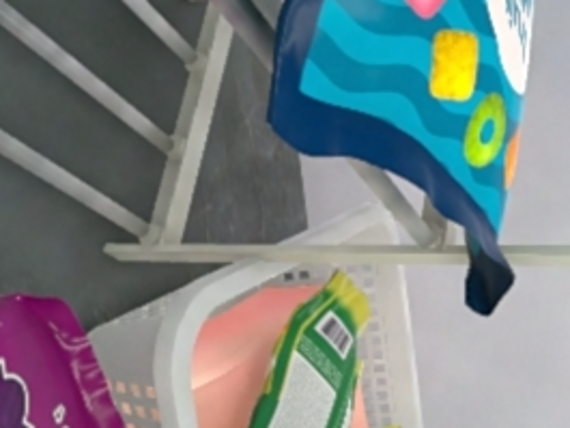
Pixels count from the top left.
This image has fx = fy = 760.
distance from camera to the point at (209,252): 40.1 centimetres
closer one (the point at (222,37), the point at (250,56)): the point at (222,37)
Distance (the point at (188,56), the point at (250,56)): 12.4 centimetres
